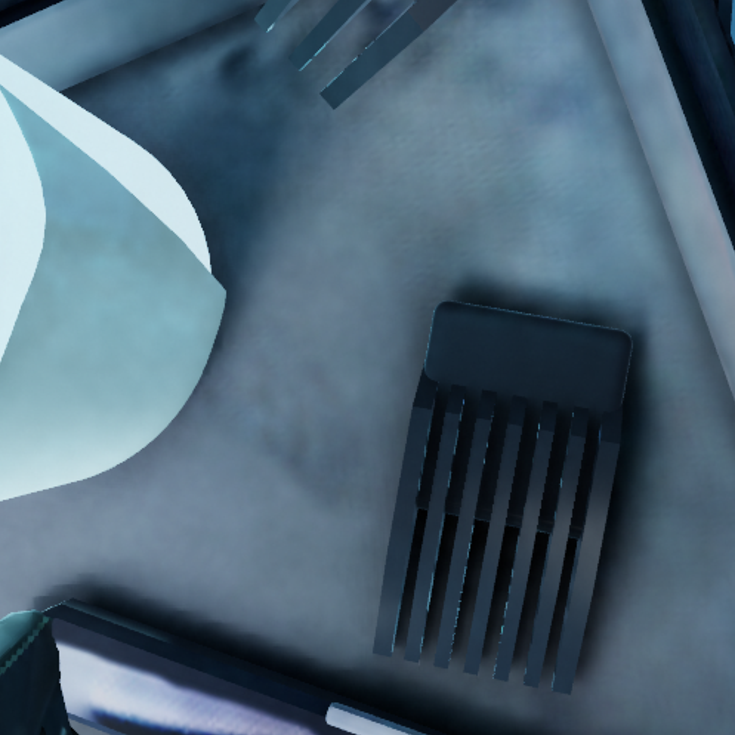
The black clipper guard at (x=509, y=417) sits 170 millimetres from the camera.
Measured point to point, the spot at (x=209, y=723) and the black clipper guard at (x=509, y=417) are 73 millimetres apart.
When the spot at (x=71, y=652) and the spot at (x=107, y=253) are compared by camera distance, the farther is the spot at (x=71, y=652).
The spot at (x=101, y=521) appears at a camera distance of 191 millimetres.
